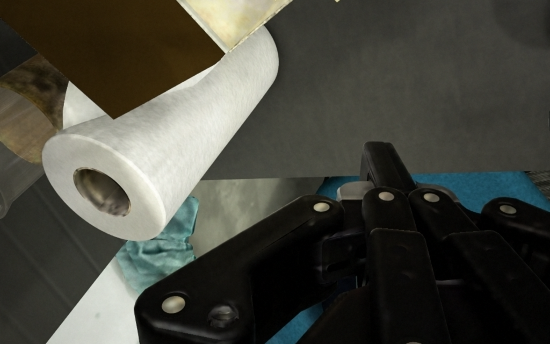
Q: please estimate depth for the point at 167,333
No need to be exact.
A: 8cm
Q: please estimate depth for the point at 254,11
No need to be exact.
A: 30cm
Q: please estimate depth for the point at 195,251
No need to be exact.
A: 96cm
